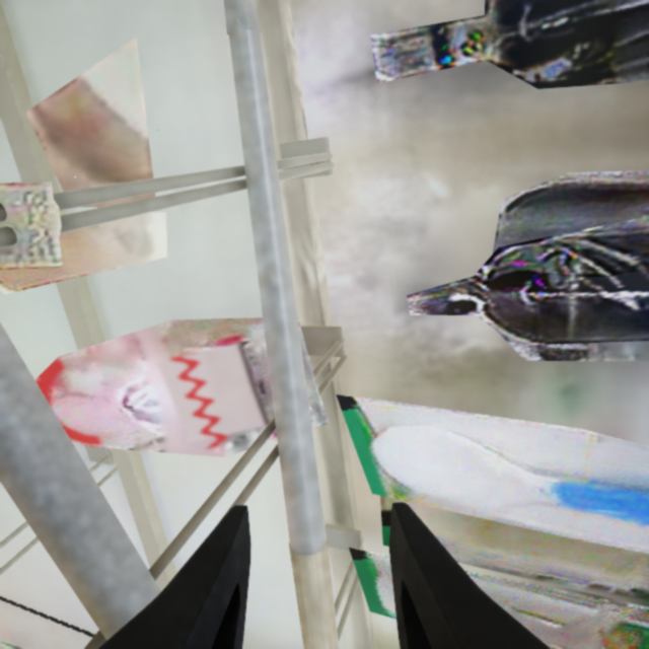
- distance from fingertips to the spot at x=289, y=441: 14.6 cm
- Up/down (gripper camera) from the gripper's centerline to the spot at x=516, y=596: down
- the spot at x=223, y=429 offset from the jaw tips along pointing direction: 19.6 cm
